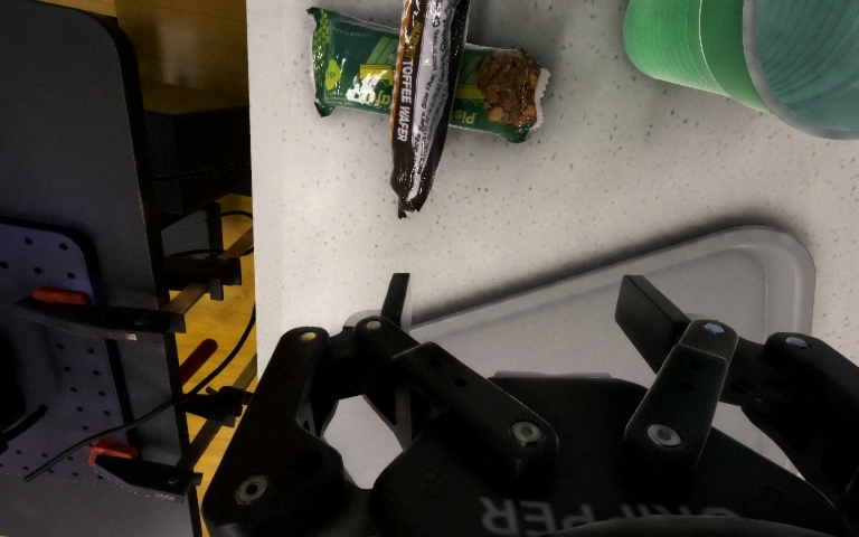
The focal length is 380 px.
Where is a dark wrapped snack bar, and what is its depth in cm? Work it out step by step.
Location: (421, 39)
Edge pixels: (391, 104), (451, 111)
Size in the image = sqrt((451 - 391)^2 + (111 - 104)^2) = 60 px
Physical size: about 3.0 cm
Distance from the camera = focal length * physical size / size in the image = 380 * 3.0 / 60 = 19.0 cm
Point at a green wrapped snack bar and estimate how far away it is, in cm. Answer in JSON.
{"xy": [360, 64], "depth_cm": 19.7}
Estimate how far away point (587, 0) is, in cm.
20.5
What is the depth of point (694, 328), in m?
0.111
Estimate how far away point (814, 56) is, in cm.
16.1
